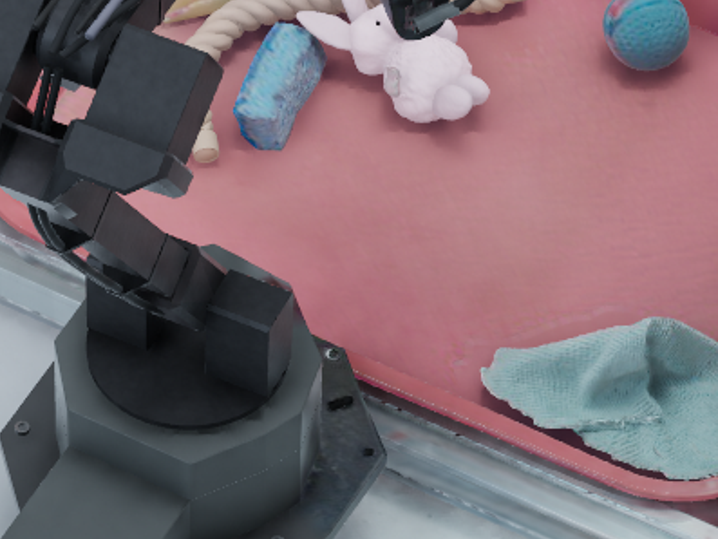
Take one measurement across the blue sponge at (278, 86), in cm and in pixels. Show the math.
Real size ~ 3.2 cm
Endpoints: (248, 71), (305, 101)
Size in the image = sqrt((305 - 248)**2 + (101 - 71)**2) = 64 px
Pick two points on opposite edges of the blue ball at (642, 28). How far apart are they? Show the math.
Real size ~ 4.1 cm
Endpoints: (602, 28), (688, 28)
Size in the image = 688 - 602 = 86 px
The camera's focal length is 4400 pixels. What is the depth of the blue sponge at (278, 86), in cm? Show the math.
Depth = focal length * real size / size in the image = 4400 * 3.2 / 64 = 220.0 cm
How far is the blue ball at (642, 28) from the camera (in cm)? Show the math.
Depth = focal length * real size / size in the image = 4400 * 4.1 / 86 = 209.8 cm
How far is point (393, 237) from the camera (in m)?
2.056
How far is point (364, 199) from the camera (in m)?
2.072
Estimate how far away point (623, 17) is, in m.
2.102
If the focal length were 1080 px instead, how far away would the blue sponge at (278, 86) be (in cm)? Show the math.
Depth = focal length * real size / size in the image = 1080 * 3.2 / 64 = 54.0 cm
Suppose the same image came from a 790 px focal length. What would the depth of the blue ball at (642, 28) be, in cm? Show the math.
Depth = focal length * real size / size in the image = 790 * 4.1 / 86 = 37.7 cm
